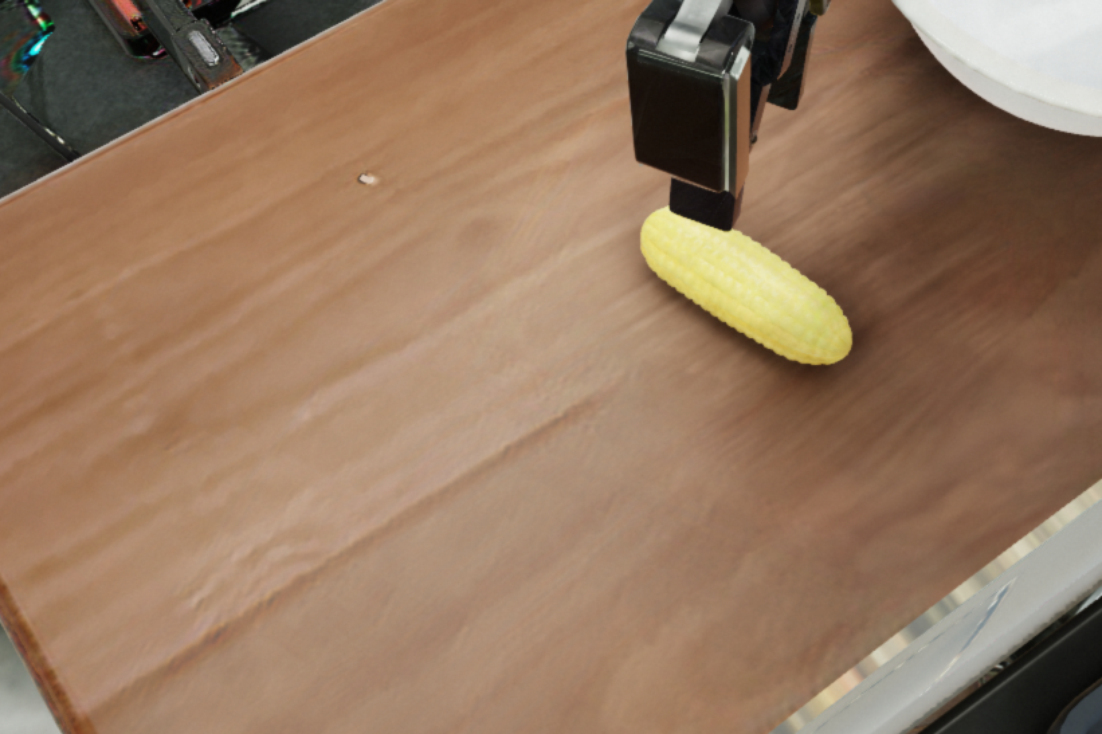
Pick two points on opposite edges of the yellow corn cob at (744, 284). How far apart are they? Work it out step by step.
Real size ≈ 8.9 cm
Edges: (644, 221), (849, 351)
Size in the image = sqrt((849 - 644)^2 + (351 - 221)^2) = 243 px
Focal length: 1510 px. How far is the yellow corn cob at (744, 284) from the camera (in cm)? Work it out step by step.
Distance from the camera = focal length * real size / size in the image = 1510 * 8.9 / 243 = 55.3 cm
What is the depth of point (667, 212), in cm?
55.4
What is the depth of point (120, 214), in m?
0.58
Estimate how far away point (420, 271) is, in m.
0.57
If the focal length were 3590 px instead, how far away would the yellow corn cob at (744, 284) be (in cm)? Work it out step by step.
Distance from the camera = focal length * real size / size in the image = 3590 * 8.9 / 243 = 131.5 cm
